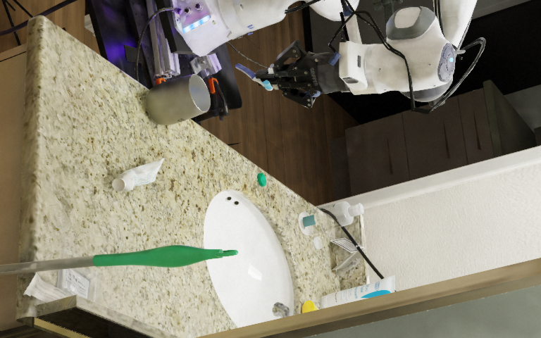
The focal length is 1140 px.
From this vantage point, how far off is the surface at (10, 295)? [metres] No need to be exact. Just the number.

1.9

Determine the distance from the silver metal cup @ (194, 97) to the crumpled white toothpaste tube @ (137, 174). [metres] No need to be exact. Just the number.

0.3

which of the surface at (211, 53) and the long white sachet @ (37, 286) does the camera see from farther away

surface at (211, 53)

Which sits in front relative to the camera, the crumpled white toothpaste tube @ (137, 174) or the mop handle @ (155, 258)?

mop handle

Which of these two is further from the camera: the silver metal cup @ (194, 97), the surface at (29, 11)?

surface at (29, 11)

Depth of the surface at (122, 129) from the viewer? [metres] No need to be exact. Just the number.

2.2

